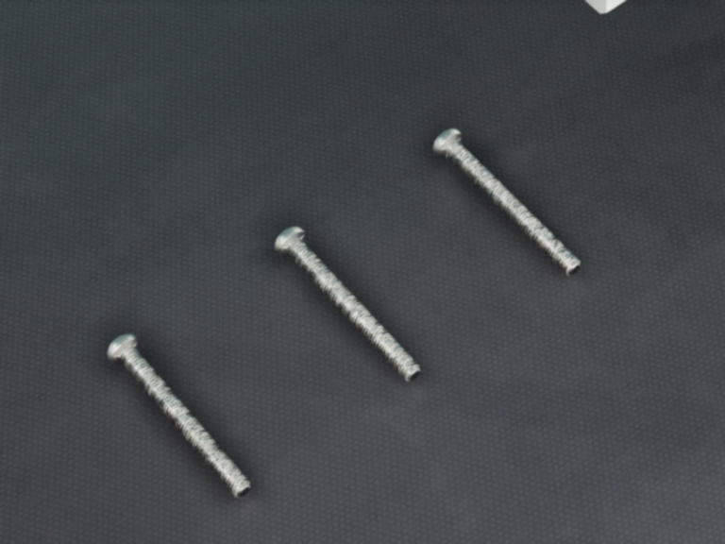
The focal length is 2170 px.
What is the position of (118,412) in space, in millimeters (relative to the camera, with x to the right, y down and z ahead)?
(-48, 28, 430)

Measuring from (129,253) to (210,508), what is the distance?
0.063 meters

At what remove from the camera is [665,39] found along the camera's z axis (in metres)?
0.477

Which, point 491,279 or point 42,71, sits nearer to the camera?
point 491,279

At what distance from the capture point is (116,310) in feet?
1.455

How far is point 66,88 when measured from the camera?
47.8cm

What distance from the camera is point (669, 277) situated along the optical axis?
1.447ft

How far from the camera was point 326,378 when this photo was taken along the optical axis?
432 mm

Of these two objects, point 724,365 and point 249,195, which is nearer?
point 724,365

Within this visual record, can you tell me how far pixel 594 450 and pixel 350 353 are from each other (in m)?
0.053

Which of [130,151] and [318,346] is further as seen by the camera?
[130,151]

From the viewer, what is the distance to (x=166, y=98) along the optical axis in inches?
18.68

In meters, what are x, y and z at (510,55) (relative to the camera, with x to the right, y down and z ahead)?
(0.032, -0.047, 0.476)

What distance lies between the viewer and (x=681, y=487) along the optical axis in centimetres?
41.3

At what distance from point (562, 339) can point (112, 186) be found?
0.102m

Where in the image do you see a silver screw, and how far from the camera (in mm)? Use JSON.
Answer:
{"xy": [522, 216], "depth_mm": 445}

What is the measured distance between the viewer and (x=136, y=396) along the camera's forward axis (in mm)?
431

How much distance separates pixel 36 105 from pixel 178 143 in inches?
1.34
